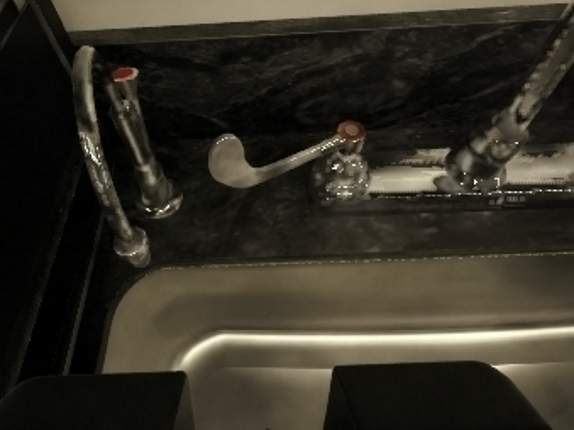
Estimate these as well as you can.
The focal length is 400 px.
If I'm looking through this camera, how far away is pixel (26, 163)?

18.7 centimeters

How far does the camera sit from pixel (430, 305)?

36.7 centimeters

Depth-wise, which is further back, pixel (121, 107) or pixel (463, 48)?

pixel (463, 48)

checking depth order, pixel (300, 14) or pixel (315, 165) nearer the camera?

pixel (300, 14)

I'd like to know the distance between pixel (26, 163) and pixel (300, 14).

19.6 centimeters

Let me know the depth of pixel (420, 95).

31.9 centimeters

